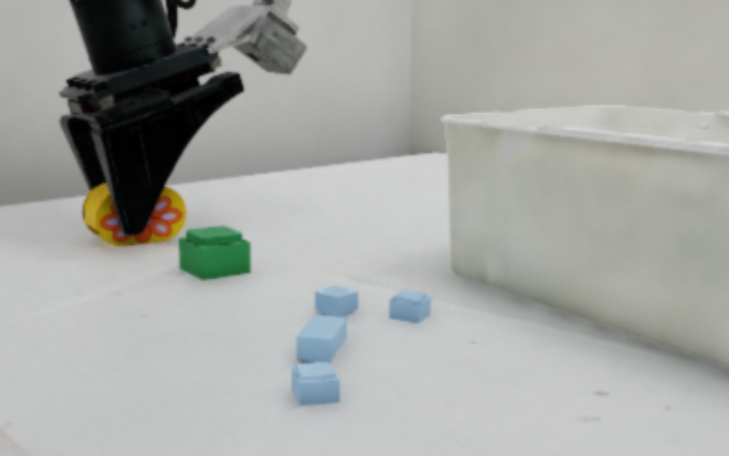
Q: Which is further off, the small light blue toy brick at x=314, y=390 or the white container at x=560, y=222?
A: the white container
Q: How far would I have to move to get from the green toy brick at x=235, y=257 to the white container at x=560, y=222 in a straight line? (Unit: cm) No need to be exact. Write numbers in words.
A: eighteen centimetres
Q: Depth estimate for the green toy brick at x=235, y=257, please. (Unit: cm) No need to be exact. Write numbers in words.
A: fifty-two centimetres
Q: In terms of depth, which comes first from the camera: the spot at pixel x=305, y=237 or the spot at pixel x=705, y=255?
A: the spot at pixel x=705, y=255
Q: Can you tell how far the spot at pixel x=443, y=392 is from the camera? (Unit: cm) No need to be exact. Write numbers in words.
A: thirty-seven centimetres
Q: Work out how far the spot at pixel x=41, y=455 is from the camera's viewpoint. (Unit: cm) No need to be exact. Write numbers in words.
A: thirty centimetres
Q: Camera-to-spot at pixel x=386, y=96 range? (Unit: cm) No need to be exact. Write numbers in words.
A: one hundred fourteen centimetres
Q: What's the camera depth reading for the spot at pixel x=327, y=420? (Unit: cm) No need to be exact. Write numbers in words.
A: thirty-four centimetres
